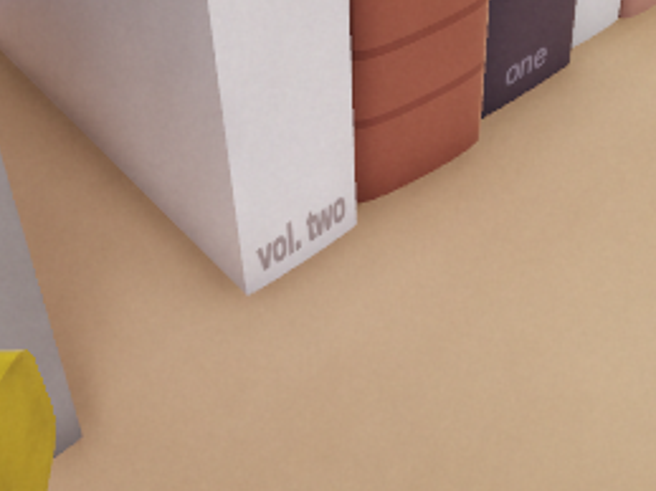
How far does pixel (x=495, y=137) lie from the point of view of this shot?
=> 351 millimetres
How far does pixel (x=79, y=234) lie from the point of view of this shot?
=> 331 millimetres
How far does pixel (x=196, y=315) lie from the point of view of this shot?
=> 310 millimetres
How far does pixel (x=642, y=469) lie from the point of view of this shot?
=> 274 millimetres
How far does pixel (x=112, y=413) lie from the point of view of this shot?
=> 291 millimetres
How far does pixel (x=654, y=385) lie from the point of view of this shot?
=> 289 millimetres
